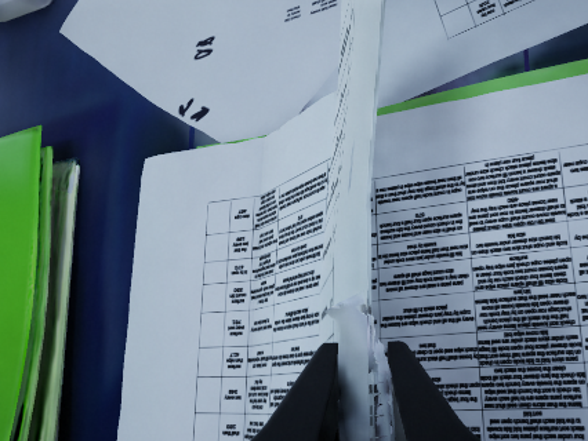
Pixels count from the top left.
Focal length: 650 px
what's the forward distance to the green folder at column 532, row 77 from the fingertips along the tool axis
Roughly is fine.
approximately 8 in
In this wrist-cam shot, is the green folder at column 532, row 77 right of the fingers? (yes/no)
yes
